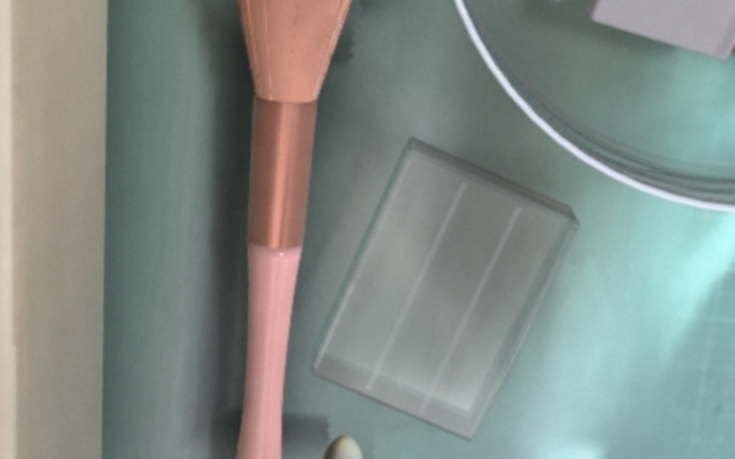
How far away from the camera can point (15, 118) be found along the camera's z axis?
22.3 cm

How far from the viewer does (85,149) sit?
0.875 feet

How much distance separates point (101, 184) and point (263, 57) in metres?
0.041

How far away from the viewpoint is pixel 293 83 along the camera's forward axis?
28.1 centimetres

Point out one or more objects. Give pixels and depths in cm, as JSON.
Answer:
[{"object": "pink soft brush", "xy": [288, 18], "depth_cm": 27.4}, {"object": "small clear plastic case", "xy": [423, 263], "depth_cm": 29.0}]

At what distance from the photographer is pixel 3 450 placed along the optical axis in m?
0.234

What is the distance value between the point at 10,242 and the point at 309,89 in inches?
3.08

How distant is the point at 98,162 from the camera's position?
27.9 cm

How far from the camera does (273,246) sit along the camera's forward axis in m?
0.291

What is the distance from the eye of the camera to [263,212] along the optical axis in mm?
289

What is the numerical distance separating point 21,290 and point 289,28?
78 mm

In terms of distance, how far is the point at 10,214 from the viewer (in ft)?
0.740

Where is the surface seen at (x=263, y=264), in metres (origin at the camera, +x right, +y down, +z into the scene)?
(-0.021, 0.007, 0.293)

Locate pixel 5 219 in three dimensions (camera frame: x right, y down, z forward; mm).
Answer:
(-57, -2, 225)
